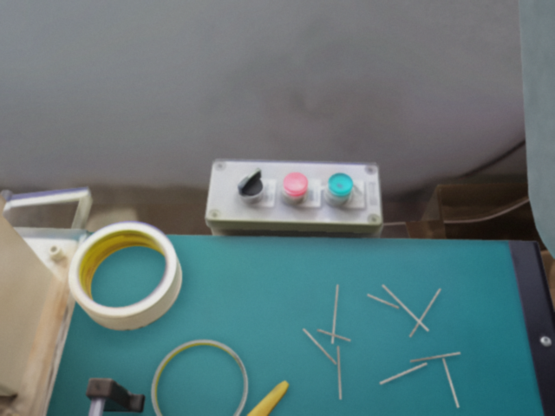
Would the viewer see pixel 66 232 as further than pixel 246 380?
Yes

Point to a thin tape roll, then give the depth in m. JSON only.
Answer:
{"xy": [184, 347], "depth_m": 0.470}

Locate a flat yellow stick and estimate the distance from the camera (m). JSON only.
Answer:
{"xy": [277, 395], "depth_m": 0.449}

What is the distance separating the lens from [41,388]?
44.3 centimetres

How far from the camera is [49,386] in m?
0.451

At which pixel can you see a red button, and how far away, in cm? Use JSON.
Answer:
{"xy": [295, 185], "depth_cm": 51.9}

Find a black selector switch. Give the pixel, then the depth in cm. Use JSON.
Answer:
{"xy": [250, 183], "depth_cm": 52.1}

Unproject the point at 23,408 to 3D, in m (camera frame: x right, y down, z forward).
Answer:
(-0.207, 0.164, 0.435)

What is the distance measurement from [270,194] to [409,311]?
0.176 meters

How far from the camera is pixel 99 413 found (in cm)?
40.0

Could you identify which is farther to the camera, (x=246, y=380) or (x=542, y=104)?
(x=246, y=380)

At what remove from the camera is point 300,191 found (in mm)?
517

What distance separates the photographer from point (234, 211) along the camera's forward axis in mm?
530

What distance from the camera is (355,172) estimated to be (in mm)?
552

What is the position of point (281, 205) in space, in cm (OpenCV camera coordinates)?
(0.4, -0.2, 53.3)

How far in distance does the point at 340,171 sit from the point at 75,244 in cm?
27.3

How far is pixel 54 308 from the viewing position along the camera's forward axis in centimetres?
48.1

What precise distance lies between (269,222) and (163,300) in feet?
0.415

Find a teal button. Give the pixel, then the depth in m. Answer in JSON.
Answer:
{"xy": [345, 186], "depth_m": 0.517}

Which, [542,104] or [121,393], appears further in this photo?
[121,393]

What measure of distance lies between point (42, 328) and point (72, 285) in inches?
1.80

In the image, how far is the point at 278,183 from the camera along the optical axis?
0.547m
